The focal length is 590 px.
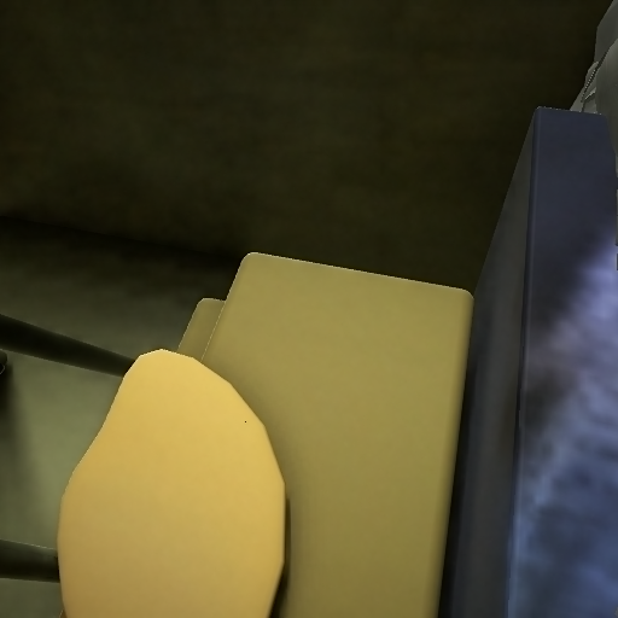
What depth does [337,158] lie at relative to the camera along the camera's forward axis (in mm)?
247

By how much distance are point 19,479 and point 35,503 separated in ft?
0.05

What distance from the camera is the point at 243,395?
0.474ft

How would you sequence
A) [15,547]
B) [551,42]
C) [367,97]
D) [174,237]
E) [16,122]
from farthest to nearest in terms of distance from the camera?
[174,237], [16,122], [367,97], [551,42], [15,547]

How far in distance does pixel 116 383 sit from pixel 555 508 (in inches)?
9.02

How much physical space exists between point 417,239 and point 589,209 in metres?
0.15

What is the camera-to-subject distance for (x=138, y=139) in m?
0.27

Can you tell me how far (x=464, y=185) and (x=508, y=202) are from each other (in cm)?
8.2

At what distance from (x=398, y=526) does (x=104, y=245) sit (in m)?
0.26

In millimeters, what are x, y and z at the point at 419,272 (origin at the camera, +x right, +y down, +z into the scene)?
(55, -18, 292)

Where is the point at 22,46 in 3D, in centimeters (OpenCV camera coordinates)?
(-11.8, -10.8, 24.0)

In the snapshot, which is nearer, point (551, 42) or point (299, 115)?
point (551, 42)

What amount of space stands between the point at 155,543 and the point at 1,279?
0.25 m

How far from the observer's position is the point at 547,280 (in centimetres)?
11.5

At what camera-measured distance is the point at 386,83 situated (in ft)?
0.70

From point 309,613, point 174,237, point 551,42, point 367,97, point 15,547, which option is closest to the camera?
point 309,613

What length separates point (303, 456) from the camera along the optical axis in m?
0.14

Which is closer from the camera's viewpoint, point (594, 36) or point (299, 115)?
point (594, 36)

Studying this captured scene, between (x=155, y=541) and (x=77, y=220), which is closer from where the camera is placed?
(x=155, y=541)

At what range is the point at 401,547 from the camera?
0.404 feet

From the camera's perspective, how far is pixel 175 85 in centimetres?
23.7

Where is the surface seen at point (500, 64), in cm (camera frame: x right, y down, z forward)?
(6.4, -8.2, 19.6)

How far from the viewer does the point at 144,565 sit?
114mm
